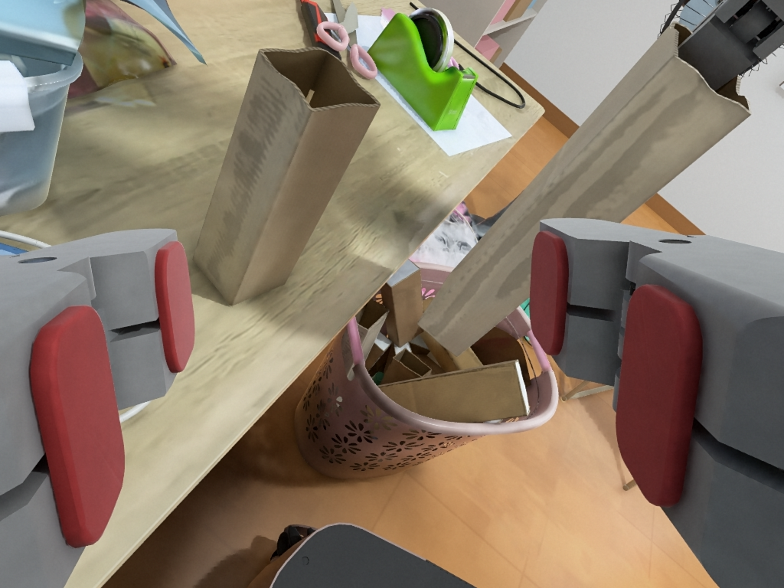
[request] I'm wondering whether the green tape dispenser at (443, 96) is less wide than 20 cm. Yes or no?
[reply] yes
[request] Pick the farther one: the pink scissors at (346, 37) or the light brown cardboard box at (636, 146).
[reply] the pink scissors
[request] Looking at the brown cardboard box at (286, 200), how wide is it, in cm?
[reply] 7.7 cm
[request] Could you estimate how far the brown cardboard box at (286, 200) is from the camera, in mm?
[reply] 324 mm
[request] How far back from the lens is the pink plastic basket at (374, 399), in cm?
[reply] 80.9 cm
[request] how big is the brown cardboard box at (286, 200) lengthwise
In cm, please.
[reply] 19.2 cm
